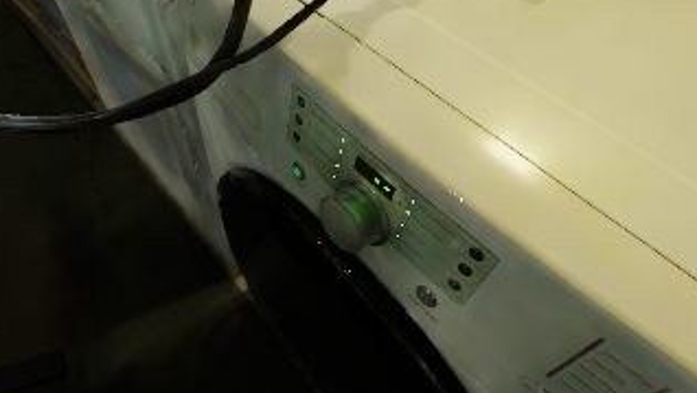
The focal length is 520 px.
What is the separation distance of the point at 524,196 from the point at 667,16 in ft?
0.579

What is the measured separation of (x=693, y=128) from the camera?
38.9 centimetres

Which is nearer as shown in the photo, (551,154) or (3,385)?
(551,154)

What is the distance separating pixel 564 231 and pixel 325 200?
0.157 metres

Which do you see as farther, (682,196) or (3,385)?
(3,385)

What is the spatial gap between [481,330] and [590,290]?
94mm

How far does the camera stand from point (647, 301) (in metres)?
0.324

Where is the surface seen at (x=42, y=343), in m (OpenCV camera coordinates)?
(-0.839, 0.404, 1.203)

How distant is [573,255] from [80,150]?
5.281 feet

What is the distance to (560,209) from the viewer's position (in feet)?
1.150

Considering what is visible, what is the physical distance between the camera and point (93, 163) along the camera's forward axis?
5.039 ft

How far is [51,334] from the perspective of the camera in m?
1.218

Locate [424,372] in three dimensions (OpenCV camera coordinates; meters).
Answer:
(0.049, 0.148, 0.465)

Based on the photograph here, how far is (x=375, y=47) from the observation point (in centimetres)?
41.9

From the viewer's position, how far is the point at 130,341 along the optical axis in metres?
1.235

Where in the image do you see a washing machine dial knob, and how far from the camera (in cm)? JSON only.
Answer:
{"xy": [349, 214], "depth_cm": 40.6}

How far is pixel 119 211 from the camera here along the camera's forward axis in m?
1.445

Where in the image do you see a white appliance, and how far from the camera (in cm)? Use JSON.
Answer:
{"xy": [145, 69], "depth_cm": 87.9}
